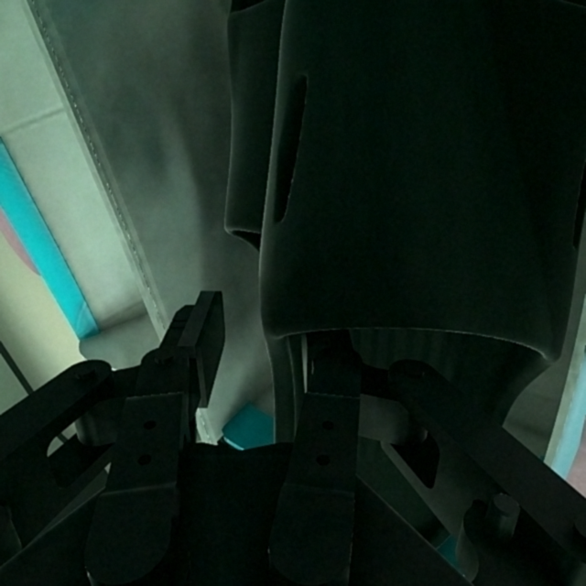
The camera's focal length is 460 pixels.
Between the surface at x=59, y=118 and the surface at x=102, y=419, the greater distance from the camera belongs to the surface at x=59, y=118.
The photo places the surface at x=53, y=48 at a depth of 18 cm.
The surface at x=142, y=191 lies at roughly 22 cm from the camera.
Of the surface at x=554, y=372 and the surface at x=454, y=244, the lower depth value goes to the surface at x=454, y=244.
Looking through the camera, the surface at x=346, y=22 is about 12 cm away.
